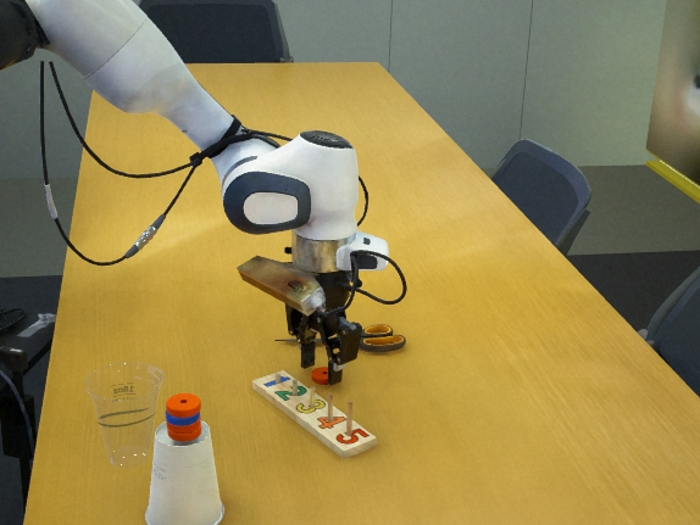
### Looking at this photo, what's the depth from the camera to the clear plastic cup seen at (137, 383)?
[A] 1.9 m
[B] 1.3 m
[B] 1.3 m

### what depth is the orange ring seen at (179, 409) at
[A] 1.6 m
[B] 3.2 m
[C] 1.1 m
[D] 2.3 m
[C] 1.1 m

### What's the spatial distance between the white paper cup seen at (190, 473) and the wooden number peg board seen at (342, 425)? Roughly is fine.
0.3 m.

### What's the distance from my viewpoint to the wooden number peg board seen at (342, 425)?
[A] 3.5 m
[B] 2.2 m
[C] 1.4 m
[C] 1.4 m

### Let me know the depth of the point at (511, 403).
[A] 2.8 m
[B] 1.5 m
[B] 1.5 m

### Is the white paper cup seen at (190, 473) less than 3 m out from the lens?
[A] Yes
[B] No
[A] Yes

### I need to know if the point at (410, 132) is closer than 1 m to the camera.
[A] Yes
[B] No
[B] No

